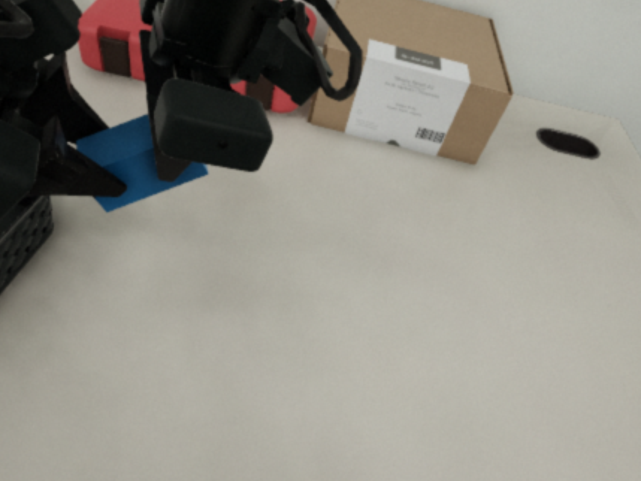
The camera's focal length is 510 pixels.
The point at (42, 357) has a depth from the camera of 389 mm.
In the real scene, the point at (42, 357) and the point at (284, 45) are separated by 293 mm, point to point.
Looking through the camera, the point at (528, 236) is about 603 mm away.
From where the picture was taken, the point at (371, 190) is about 601 mm away.
